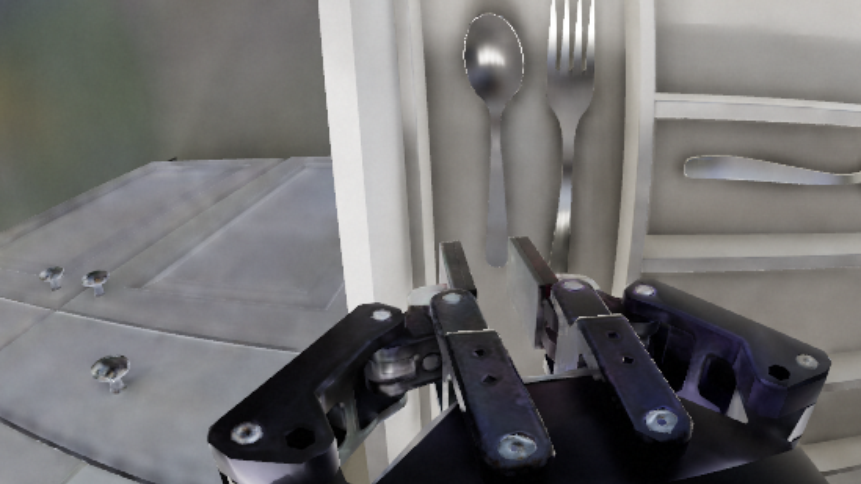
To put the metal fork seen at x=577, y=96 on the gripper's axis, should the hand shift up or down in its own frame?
It's up.
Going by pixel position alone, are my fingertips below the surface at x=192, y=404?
No.
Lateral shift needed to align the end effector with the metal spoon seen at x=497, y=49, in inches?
That's 0.8 inches right.
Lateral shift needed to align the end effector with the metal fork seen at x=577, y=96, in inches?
That's 2.3 inches right.
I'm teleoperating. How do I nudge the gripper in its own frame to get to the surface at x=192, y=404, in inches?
Shift 6.4 inches left, 6.0 inches down and 3.9 inches forward.
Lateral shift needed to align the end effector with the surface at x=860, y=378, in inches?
That's 10.2 inches right.
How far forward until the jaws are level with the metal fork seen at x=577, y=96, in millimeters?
Around 80 millimeters to go.
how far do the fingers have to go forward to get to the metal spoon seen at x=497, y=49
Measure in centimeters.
About 8.7 centimeters.
